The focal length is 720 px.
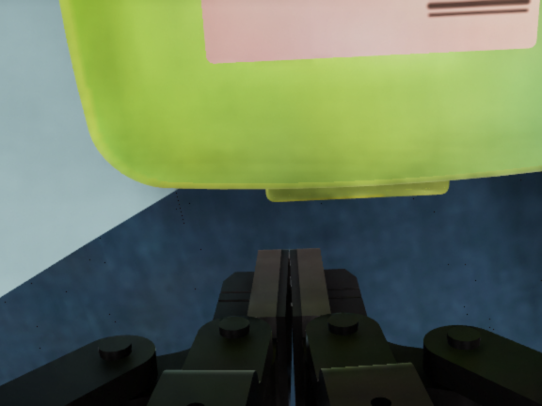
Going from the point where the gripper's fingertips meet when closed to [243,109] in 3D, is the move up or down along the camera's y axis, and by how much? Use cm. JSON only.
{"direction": "up", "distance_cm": 3.6}

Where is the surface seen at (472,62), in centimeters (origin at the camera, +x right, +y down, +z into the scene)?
(3.0, -2.1, 10.7)

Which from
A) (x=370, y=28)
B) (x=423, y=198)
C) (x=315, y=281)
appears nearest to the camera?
(x=370, y=28)

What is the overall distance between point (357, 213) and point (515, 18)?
9.8cm

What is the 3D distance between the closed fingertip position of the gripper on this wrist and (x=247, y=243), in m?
0.048

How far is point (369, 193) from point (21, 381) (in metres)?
0.064

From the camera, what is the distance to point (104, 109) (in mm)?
113

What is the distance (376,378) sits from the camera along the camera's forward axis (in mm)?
91

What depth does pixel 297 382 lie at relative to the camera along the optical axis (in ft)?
0.415

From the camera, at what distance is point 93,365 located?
108mm

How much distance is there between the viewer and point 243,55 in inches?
4.22

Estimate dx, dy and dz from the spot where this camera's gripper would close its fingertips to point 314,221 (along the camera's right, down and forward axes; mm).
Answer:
(8, -16, 43)

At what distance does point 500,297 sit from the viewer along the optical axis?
0.676ft

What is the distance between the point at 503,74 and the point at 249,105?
39 millimetres

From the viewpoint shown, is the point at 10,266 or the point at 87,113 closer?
the point at 87,113

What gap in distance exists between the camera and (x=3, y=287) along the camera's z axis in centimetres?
20.6

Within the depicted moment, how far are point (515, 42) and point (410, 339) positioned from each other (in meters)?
0.124

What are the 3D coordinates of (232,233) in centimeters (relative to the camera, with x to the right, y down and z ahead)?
(-1.1, 0.8, 20.0)

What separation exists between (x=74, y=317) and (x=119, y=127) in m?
0.112

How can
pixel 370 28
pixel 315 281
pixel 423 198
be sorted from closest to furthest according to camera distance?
pixel 370 28 → pixel 315 281 → pixel 423 198

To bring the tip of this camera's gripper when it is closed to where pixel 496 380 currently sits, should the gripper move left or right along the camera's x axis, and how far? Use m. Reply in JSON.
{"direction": "right", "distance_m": 0.027}

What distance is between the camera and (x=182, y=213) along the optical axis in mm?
198

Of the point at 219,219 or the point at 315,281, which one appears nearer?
the point at 315,281

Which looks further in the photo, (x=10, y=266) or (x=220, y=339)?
(x=10, y=266)

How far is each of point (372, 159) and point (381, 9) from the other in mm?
23

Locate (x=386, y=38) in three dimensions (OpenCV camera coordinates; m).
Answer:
(0.017, -0.024, 0.106)

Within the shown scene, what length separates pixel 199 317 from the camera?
0.210m
